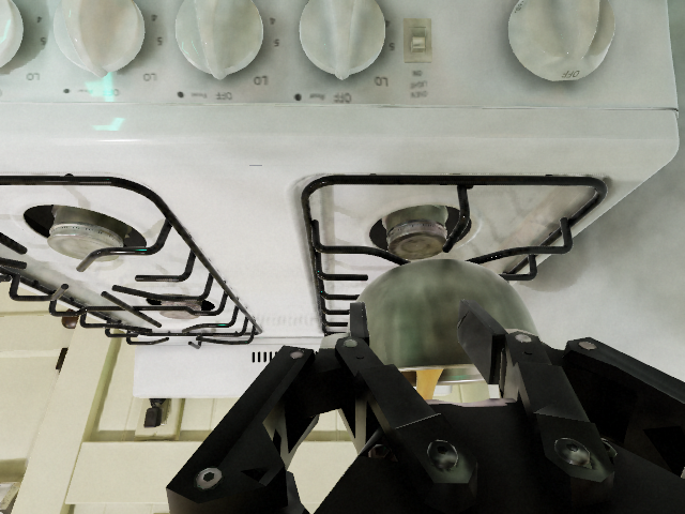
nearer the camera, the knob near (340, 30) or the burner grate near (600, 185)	knob
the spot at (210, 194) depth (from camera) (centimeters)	24.9
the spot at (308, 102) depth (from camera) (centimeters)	21.3
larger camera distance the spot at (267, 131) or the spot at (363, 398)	spot at (267, 131)
